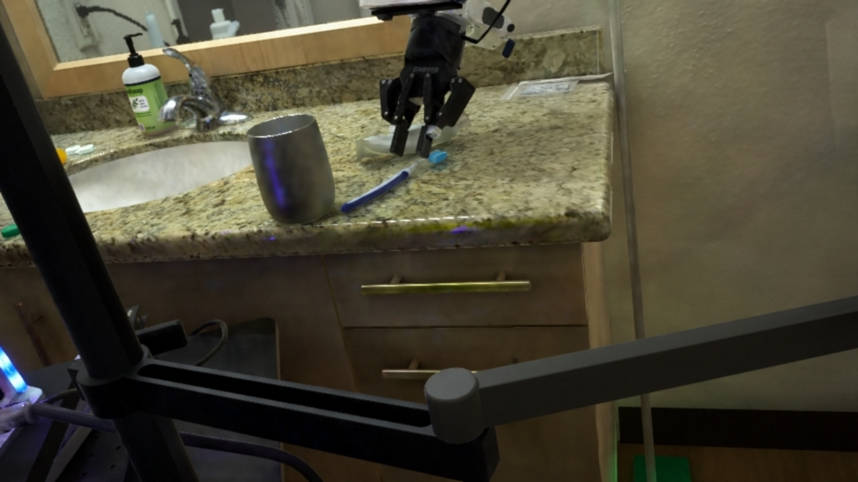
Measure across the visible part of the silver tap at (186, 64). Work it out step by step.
Physical span ≈ 9.4 cm
Opposite edges: (176, 49), (205, 92)
Apparent span = √((205 − 176)² + (92 − 49)²) = 52 px
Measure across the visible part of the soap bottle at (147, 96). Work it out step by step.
Physical span ≈ 12.9 cm
Opposite edges: (138, 67), (160, 135)
Apparent span = √((160 − 138)² + (135 − 67)²) = 71 px
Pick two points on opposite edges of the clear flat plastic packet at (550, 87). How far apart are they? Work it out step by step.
Physical span ≈ 11.9 cm
Opposite edges: (504, 93), (576, 84)
Apparent span = √((576 − 504)² + (93 − 84)²) = 73 px
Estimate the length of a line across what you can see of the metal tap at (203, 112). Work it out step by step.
Physical span ≈ 6.5 cm
Opposite edges: (201, 94), (206, 129)
Apparent span = √((206 − 201)² + (129 − 94)²) = 35 px
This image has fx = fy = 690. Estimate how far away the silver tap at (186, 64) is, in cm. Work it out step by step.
Depth = focal length × physical span ÷ apparent span = 690 × 9.4 ÷ 52 = 124.7 cm
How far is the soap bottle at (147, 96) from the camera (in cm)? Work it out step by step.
Depth = focal length × physical span ÷ apparent span = 690 × 12.9 ÷ 71 = 125.4 cm
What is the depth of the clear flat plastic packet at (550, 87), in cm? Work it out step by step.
Depth = focal length × physical span ÷ apparent span = 690 × 11.9 ÷ 73 = 112.5 cm
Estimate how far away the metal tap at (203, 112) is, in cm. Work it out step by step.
Depth = focal length × physical span ÷ apparent span = 690 × 6.5 ÷ 35 = 128.1 cm
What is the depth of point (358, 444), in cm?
32.6
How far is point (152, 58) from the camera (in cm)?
134.3
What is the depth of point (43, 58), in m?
1.402
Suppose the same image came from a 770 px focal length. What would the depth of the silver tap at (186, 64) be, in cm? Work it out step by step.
Depth = focal length × physical span ÷ apparent span = 770 × 9.4 ÷ 52 = 139.2 cm
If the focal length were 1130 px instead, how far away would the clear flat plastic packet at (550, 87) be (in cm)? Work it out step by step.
Depth = focal length × physical span ÷ apparent span = 1130 × 11.9 ÷ 73 = 184.2 cm
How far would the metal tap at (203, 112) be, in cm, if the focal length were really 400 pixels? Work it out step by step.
Depth = focal length × physical span ÷ apparent span = 400 × 6.5 ÷ 35 = 74.3 cm
